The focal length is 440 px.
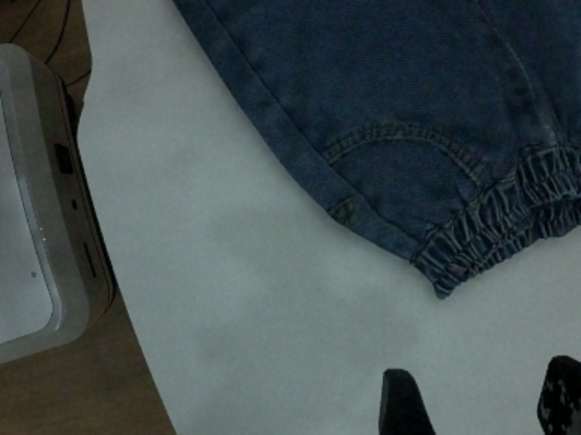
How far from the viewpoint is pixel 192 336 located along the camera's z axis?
0.283m

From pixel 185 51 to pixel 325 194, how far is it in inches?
5.26

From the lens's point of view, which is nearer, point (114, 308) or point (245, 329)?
point (245, 329)

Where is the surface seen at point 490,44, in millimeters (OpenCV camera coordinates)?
(138, -129, 275)

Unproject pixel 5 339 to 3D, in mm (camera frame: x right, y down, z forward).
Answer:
(-444, 168, 559)

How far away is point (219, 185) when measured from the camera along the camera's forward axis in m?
0.282

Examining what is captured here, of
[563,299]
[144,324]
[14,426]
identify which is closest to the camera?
[144,324]

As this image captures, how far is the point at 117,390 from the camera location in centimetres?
98.2

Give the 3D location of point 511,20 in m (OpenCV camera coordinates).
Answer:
(0.168, -0.163, 0.294)

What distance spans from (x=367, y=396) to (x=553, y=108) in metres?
0.268

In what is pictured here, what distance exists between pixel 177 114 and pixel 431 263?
0.195 meters

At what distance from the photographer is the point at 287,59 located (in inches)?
10.65

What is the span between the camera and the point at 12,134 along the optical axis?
1.821 ft

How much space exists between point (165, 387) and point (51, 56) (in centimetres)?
97.0

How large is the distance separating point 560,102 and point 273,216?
24.2cm

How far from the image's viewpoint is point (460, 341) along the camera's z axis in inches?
12.33

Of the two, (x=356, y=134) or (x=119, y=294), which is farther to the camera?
(x=119, y=294)

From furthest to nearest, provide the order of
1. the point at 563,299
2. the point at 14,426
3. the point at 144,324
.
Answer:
the point at 14,426, the point at 563,299, the point at 144,324

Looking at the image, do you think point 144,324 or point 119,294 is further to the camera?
point 119,294

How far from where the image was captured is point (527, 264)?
0.320 metres

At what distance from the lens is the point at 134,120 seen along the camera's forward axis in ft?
0.894

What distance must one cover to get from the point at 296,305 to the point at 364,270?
53 mm

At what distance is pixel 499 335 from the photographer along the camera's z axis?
319mm
